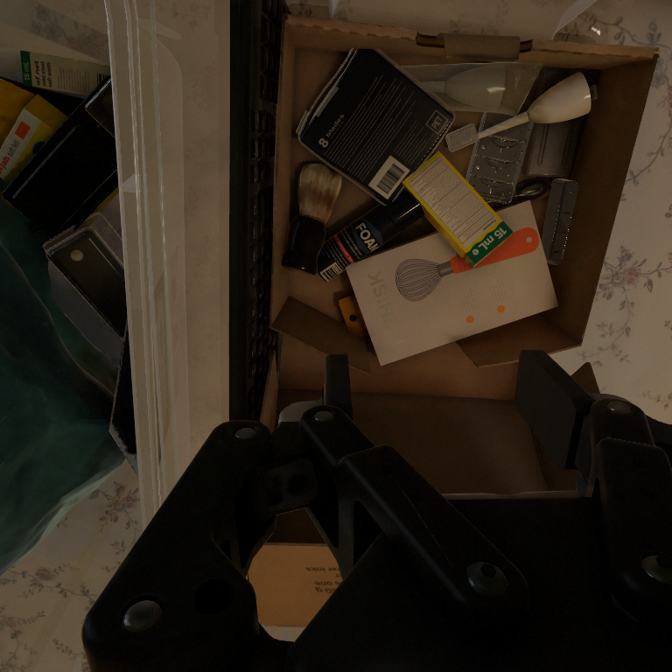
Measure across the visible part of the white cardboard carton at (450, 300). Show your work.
Real size ≈ 11.2 cm
Endpoints: (428, 234), (463, 338)
Apparent size = sqrt((463 - 428)^2 + (338 - 234)^2) = 110 px
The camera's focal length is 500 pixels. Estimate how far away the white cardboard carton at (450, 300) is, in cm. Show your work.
Depth = focal length * real size / apparent size = 500 * 11.2 / 110 = 50.9 cm
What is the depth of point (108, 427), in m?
0.379
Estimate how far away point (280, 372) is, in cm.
55.1
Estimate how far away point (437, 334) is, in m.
0.516
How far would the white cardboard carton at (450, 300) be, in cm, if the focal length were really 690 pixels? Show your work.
Depth = focal length * real size / apparent size = 690 * 11.2 / 110 = 70.3 cm
